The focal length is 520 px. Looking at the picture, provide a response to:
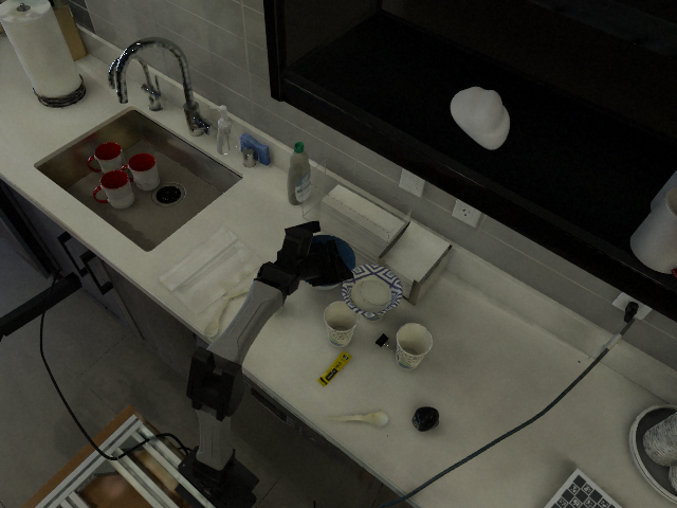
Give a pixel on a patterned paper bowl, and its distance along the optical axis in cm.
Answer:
[380,291], 133.8 cm

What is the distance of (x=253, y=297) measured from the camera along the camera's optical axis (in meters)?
1.03

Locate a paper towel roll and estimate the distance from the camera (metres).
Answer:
[51, 79], 1.783 metres

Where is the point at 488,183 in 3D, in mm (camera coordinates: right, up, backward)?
(236, 111, -825)

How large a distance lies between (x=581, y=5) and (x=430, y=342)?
2.778 ft

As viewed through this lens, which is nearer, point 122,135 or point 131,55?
point 131,55

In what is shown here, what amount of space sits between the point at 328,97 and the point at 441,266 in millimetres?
694

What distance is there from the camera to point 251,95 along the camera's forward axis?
5.273 feet

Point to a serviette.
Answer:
(416,264)

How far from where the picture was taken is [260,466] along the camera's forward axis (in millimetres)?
1999

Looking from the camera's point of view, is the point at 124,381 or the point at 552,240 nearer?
the point at 552,240

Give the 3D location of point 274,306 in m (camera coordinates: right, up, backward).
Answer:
(-0.129, -0.105, -1.053)

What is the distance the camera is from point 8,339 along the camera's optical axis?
225.7cm

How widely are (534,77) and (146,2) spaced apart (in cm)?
125.0

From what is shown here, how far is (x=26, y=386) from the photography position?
2.14 meters

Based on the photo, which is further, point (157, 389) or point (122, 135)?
point (157, 389)

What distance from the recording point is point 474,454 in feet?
3.71

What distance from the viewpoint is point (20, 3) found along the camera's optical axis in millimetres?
1643

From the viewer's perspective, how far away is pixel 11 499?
1890 mm

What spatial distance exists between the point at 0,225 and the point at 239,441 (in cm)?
132.2
